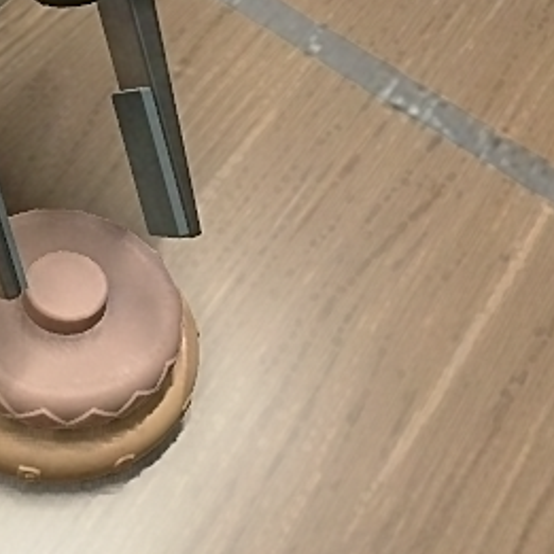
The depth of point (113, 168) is 453 mm.
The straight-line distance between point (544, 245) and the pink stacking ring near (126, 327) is 184 mm.
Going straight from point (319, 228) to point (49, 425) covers 141 mm.
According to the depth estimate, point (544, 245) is 481 mm from the camera.
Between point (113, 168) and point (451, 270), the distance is 129 mm.
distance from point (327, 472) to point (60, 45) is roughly 196 mm
